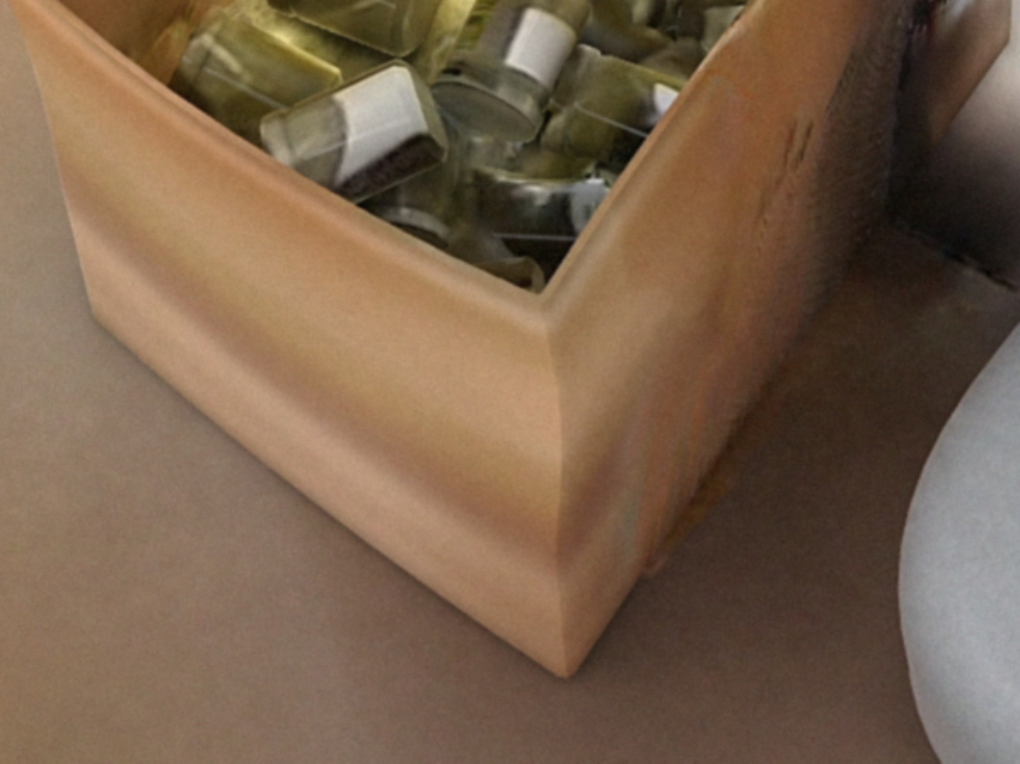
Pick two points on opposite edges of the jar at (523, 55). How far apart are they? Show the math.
Physical span ≈ 8.0 cm
Opposite edges: (464, 25), (559, 73)
Apparent span = √((559 - 464)² + (73 - 25)²) = 106 px
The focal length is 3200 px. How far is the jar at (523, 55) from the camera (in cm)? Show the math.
Depth = focal length · physical span / apparent span = 3200 · 8.0 / 106 = 241.5 cm
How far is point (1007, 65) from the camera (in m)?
2.690
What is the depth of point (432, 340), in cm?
210.2
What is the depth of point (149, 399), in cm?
257.5
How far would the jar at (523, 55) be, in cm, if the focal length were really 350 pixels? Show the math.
Depth = focal length · physical span / apparent span = 350 · 8.0 / 106 = 26.4 cm
